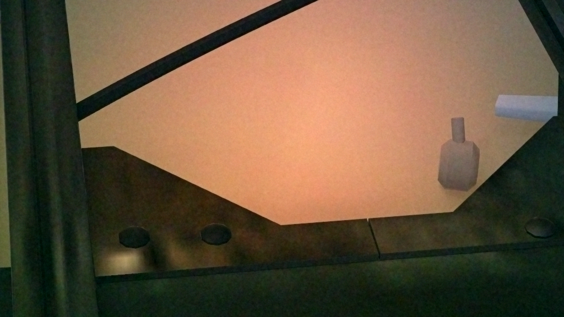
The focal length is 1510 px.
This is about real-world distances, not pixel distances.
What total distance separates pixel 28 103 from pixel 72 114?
0.045 ft

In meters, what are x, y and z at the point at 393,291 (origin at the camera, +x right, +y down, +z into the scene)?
(0.029, 0.035, 0.393)

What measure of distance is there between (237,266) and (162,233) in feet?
0.077

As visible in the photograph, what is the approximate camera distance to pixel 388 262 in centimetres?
40.3

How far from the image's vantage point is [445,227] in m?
0.411

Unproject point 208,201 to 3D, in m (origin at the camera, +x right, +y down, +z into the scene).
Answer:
(-0.020, 0.012, 0.415)

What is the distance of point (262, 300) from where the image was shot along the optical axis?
0.389 meters

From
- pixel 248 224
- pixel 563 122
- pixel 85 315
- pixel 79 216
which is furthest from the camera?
pixel 563 122

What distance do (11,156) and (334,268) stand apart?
0.298 feet

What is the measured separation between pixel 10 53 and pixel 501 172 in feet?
0.480

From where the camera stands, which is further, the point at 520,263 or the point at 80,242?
the point at 520,263

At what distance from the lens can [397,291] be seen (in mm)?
394

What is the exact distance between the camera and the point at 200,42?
1.511 feet

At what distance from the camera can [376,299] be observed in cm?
39.1

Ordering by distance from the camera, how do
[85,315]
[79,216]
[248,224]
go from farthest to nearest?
[248,224] > [79,216] > [85,315]

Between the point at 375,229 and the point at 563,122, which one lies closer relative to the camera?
the point at 375,229

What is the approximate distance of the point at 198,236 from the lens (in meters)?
0.404

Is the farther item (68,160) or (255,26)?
(255,26)

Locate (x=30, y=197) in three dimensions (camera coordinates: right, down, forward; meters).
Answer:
(-0.065, 0.010, 0.387)

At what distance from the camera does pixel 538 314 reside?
1.275 feet

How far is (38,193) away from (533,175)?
140 mm

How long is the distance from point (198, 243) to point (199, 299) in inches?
0.75

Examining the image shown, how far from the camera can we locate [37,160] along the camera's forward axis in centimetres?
40.9
